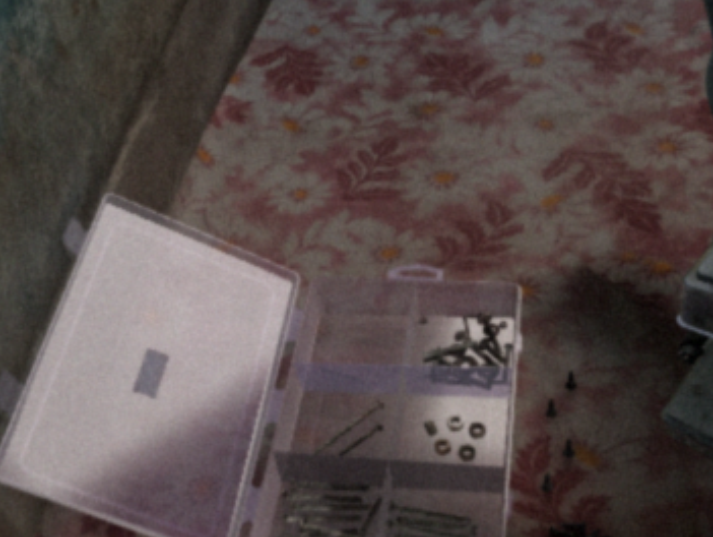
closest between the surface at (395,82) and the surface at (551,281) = the surface at (551,281)
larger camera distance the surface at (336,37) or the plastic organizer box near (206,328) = the surface at (336,37)
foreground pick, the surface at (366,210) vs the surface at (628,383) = the surface at (628,383)
